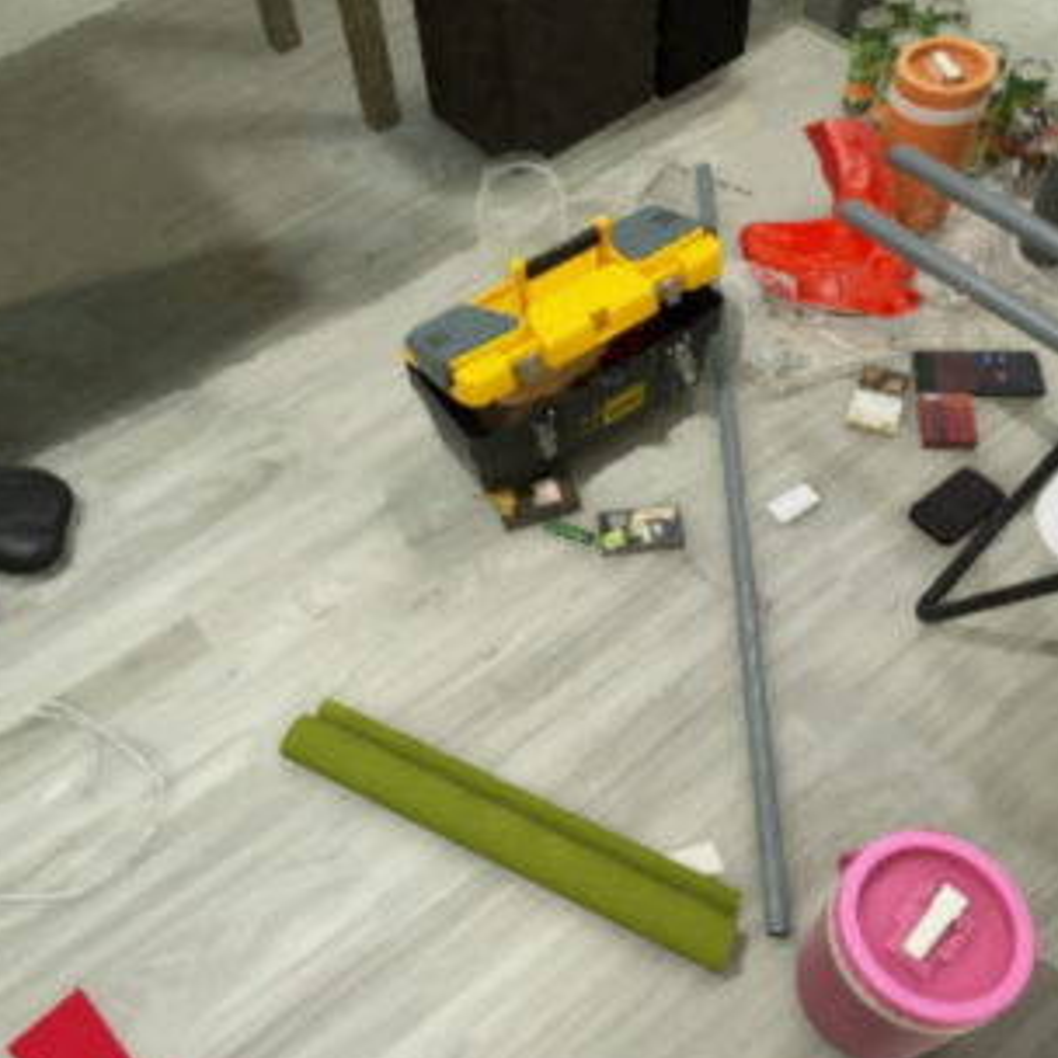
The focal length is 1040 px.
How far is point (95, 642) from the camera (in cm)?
124.6
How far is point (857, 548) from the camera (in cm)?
119.9
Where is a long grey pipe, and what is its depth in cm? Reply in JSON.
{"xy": [760, 795], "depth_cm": 103.2}
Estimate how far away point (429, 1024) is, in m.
0.970
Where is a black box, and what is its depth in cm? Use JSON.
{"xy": [551, 26], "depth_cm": 146.7}
